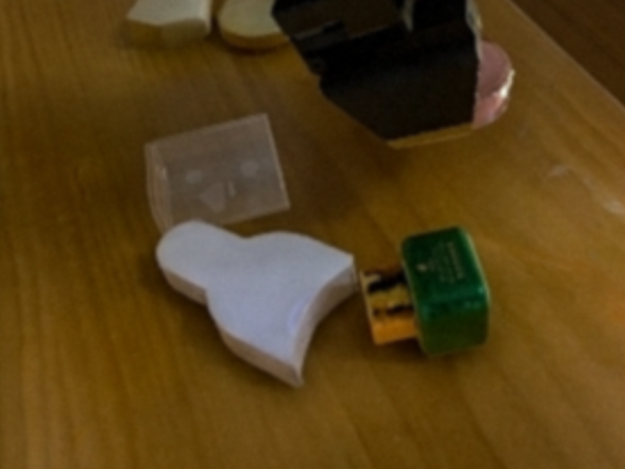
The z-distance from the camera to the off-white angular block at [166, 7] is 42.4 centimeters.
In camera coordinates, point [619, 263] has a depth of 30.0 centimeters.
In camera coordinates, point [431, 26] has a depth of 22.8 centimeters.
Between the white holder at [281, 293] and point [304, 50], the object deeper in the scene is the white holder at [281, 293].
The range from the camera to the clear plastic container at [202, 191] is 31.8 centimeters.
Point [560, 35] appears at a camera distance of 151.3 centimeters.
